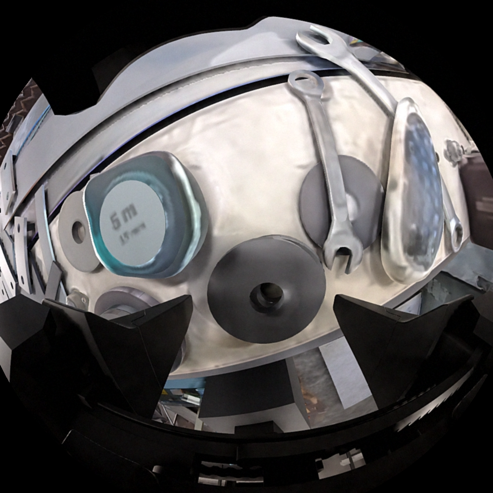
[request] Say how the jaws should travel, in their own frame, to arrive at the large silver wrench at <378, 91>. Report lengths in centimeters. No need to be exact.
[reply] right: 10cm, up: 17cm, forward: 2cm
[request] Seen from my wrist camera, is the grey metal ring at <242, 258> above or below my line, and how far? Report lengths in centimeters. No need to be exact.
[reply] up: 3cm
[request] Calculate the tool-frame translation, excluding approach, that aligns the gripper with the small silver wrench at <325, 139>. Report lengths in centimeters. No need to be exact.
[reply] right: 4cm, up: 10cm
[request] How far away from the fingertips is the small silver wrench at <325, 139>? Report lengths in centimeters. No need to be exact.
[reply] 11cm
